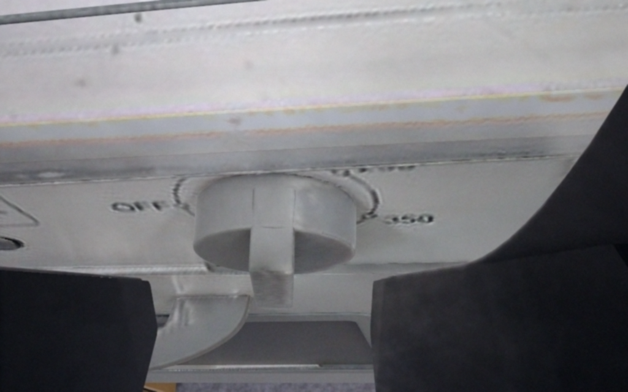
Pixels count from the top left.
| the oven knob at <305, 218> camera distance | 6 inches |
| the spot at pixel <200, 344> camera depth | 10 inches |
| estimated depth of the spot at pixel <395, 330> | 4 inches |
